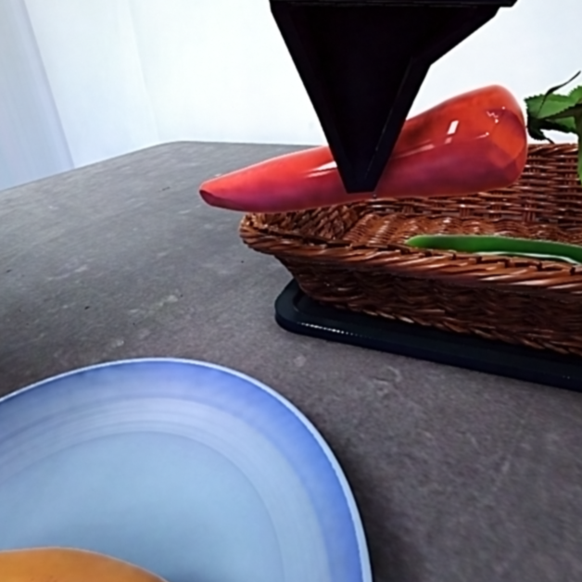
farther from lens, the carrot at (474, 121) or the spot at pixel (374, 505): The spot at pixel (374, 505).
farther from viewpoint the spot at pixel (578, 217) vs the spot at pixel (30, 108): The spot at pixel (30, 108).
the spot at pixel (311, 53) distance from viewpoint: 13 centimetres.
